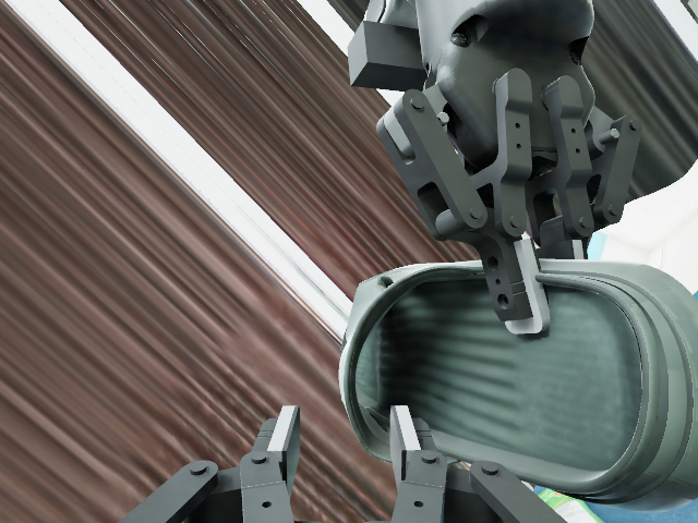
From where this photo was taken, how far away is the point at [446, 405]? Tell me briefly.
Close to 0.261m.
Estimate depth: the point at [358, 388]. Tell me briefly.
Roughly 0.365m from the viewpoint.
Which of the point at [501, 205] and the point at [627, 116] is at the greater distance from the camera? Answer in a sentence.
The point at [627, 116] lies farther out.
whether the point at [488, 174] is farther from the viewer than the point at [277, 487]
yes
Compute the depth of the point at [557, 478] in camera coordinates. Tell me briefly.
Depth: 0.165m.
